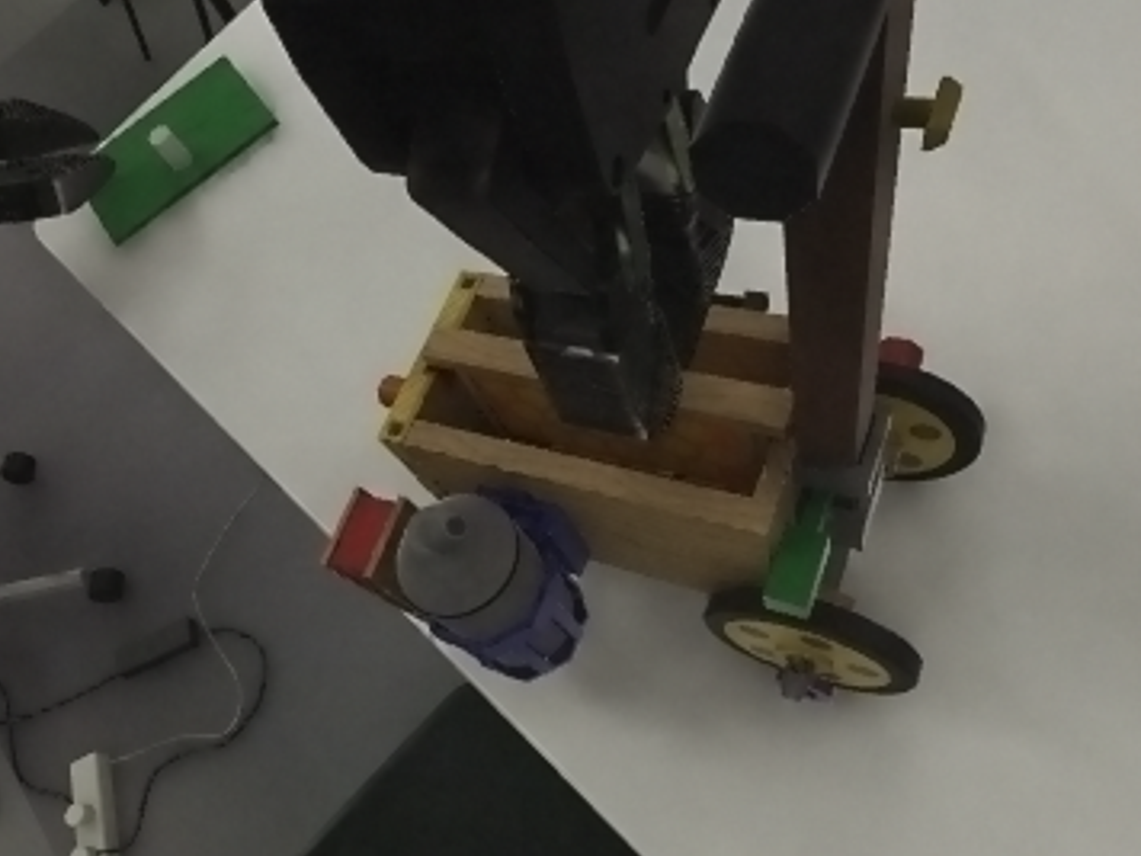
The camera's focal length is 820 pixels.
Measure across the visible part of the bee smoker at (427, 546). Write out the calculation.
True size: about 7.8 cm
Edge pixels: (346, 509), (535, 596)
Apparent size = sqrt((535 - 346)^2 + (596 - 509)^2) = 208 px
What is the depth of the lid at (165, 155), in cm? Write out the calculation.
True size: about 15.0 cm
Edge pixels: (93, 210), (253, 88)
Apparent size = sqrt((253 - 93)^2 + (210 - 88)^2) = 201 px
Distance from the camera = focal length * true size / apparent size = 820 * 15.0 / 201 = 61.2 cm
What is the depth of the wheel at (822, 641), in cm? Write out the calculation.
True size: about 7.4 cm
Edge pixels: (708, 606), (919, 672)
Apparent size = sqrt((919 - 708)^2 + (672 - 606)^2) = 221 px
Distance from the camera = focal length * true size / apparent size = 820 * 7.4 / 221 = 27.5 cm
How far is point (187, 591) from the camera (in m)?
1.47
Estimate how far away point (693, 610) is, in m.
0.37
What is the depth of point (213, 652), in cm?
140.2
